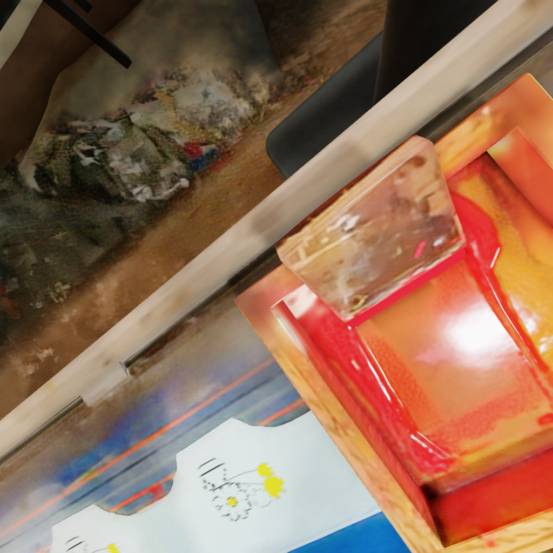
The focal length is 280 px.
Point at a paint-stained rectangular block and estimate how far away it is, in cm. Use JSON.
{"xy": [411, 210], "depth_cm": 17.2}
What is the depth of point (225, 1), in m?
1.133
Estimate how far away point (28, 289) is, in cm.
156.6
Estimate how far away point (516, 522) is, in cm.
19.0
